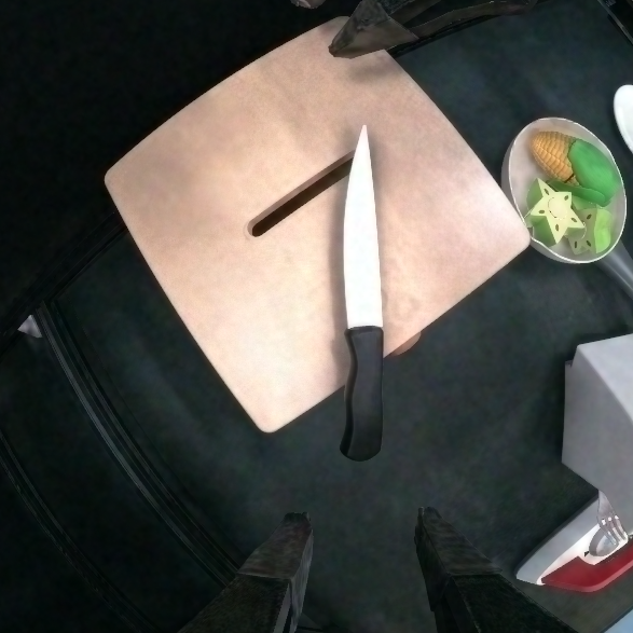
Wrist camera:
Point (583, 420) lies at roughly 21.9 cm from the camera.
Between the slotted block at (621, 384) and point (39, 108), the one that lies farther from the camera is the slotted block at (621, 384).
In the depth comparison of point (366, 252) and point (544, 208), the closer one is point (366, 252).
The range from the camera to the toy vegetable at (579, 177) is 20.5 cm.
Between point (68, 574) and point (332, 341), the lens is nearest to point (332, 341).
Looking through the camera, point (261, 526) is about 27.1 cm away.
